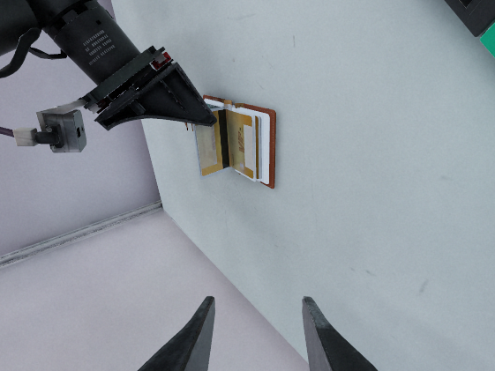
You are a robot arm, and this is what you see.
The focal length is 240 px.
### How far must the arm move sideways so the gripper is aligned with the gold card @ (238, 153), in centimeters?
left by 3 cm

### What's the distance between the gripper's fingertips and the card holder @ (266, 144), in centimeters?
approximately 20 cm

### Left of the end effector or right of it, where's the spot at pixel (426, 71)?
right

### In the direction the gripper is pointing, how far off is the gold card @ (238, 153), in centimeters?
approximately 19 cm

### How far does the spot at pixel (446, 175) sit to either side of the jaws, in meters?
right by 0.13 m

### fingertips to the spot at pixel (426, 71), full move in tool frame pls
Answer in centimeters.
right by 11 cm / up by 16 cm / forward by 2 cm

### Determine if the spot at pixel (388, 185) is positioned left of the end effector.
no

